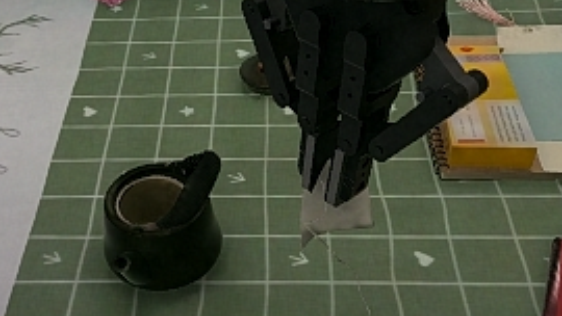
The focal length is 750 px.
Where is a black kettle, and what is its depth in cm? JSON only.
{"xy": [171, 256], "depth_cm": 54.2}
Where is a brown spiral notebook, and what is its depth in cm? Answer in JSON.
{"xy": [465, 175], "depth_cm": 63.3}
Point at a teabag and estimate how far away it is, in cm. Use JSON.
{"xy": [344, 217], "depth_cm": 40.9}
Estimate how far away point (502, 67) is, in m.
0.690
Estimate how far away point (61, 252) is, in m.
0.603
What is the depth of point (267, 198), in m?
0.634
